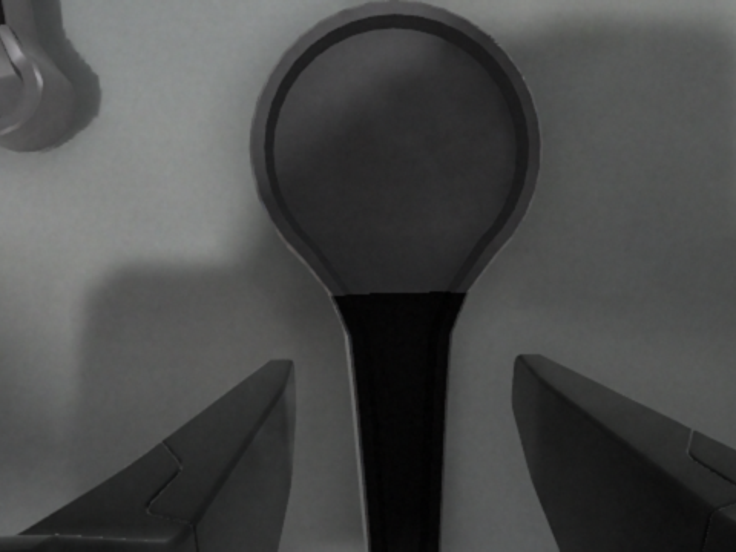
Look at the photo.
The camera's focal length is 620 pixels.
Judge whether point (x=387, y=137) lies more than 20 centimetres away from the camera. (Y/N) N
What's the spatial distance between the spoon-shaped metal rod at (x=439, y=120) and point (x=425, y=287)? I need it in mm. Just about 32 millimetres.
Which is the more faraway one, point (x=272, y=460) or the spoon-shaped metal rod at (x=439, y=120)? That's the spoon-shaped metal rod at (x=439, y=120).
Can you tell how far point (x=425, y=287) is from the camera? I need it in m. The camera is 0.121 metres from point (x=425, y=287).
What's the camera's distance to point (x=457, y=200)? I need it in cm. Roughly 12.0 centimetres from the viewpoint.
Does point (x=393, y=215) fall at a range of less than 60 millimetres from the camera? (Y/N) N
